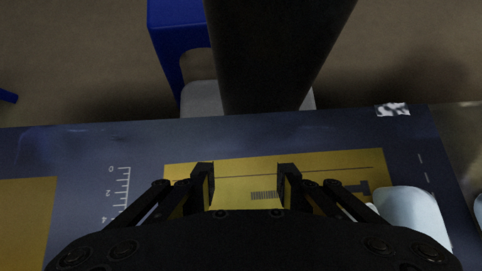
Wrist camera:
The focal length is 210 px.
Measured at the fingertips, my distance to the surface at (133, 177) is 10.9 cm.
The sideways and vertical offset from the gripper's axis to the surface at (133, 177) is 9.2 cm left and 2.6 cm down.
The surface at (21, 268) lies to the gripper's left.
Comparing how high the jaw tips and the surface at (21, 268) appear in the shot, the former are higher.
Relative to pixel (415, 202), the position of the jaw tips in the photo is higher.
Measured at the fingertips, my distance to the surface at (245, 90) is 12.7 cm.
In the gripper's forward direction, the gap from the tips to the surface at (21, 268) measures 1.7 cm.
